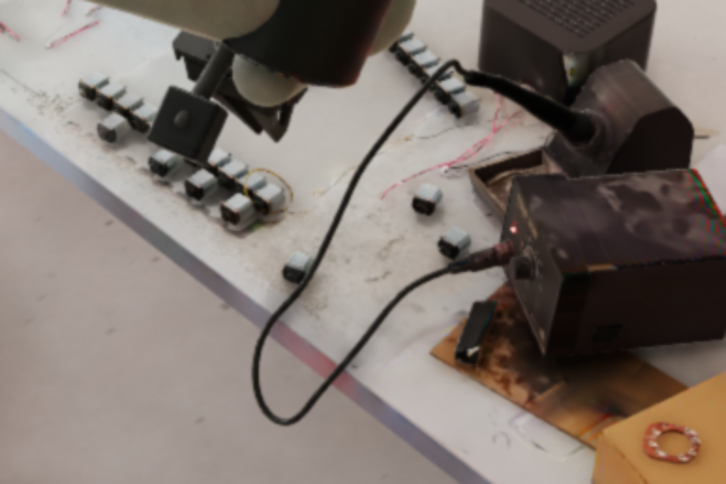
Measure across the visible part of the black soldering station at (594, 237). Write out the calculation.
Physical size ≈ 13.1 cm
Edge pixels: (590, 176), (604, 352)
Size in pixels = √((604 − 590)² + (352 − 176)²) = 177 px
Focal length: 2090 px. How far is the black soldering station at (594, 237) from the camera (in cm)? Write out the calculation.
Depth = focal length × physical size / size in pixels = 2090 × 13.1 / 177 = 154.7 cm
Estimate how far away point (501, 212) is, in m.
1.603
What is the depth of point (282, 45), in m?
1.019
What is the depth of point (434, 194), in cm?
162.0
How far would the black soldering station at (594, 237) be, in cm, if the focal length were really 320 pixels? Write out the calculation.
Depth = focal length × physical size / size in pixels = 320 × 13.1 / 177 = 23.7 cm
